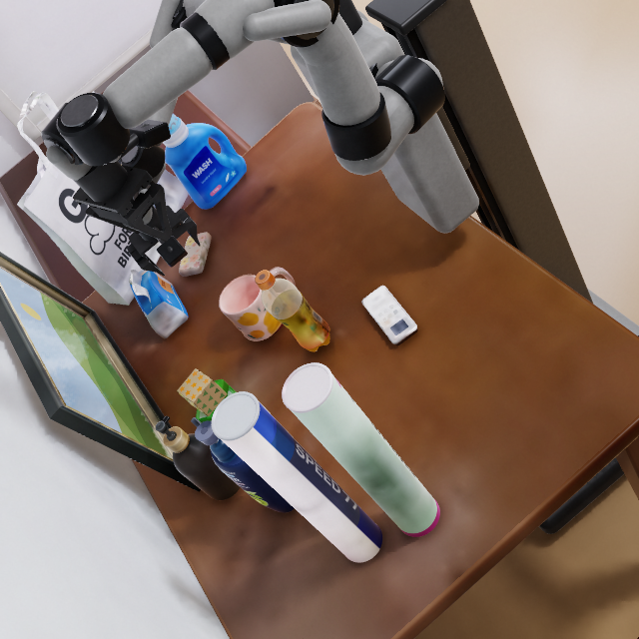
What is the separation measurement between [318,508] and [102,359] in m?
0.744

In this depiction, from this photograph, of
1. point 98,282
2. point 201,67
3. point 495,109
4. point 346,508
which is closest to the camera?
point 201,67

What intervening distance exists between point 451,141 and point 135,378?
798mm

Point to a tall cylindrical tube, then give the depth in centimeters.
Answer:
[370, 468], 124.6 centimeters

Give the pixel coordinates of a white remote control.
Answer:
(404, 326)

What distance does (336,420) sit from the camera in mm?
1159

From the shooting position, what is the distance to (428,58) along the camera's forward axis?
1.454m

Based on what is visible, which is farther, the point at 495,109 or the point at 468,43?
the point at 495,109

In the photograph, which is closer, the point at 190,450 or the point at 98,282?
the point at 190,450

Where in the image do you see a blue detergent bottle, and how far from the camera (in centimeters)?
(202, 175), 205.8 centimeters

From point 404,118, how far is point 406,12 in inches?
8.52

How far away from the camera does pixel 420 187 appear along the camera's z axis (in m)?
1.541

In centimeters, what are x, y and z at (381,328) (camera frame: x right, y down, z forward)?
(11.2, 1.7, 165.7)

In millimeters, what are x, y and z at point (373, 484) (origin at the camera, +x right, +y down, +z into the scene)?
(75, 228, 1277)

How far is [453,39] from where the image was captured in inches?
56.98

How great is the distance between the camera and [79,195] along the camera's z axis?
1.192 meters

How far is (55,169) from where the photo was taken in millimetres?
1861

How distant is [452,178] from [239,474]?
0.606 m

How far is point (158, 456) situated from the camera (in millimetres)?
1559

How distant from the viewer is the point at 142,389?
72.61 inches
